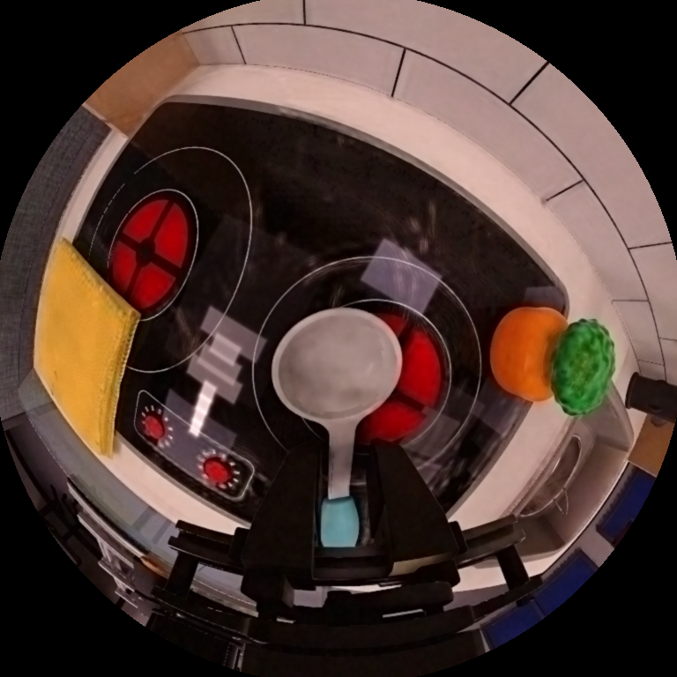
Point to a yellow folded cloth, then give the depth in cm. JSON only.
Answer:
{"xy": [87, 335], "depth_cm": 7.0}

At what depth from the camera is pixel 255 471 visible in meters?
0.087

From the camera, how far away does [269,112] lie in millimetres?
72

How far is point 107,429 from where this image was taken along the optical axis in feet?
0.265

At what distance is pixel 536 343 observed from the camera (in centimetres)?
6.0

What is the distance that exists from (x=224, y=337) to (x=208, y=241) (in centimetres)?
3.8

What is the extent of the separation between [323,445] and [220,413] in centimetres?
4.3

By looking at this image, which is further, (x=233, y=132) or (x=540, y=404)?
(x=540, y=404)

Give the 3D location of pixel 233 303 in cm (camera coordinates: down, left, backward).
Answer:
(-1.3, 3.8, -8.1)

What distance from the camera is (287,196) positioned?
0.253ft

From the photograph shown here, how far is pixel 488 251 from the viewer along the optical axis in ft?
0.265

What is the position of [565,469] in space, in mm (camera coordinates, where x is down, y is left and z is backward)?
(146, -253, -151)

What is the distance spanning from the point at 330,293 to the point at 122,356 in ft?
0.324

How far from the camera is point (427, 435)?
0.088 meters

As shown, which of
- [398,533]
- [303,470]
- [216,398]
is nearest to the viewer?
[398,533]

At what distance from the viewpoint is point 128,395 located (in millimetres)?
83

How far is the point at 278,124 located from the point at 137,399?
14.2cm

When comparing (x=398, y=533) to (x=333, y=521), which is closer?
(x=398, y=533)

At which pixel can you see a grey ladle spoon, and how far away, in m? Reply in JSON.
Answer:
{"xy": [321, 358], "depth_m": 0.077}

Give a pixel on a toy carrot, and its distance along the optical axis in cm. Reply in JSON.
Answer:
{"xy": [535, 359], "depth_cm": 6.0}
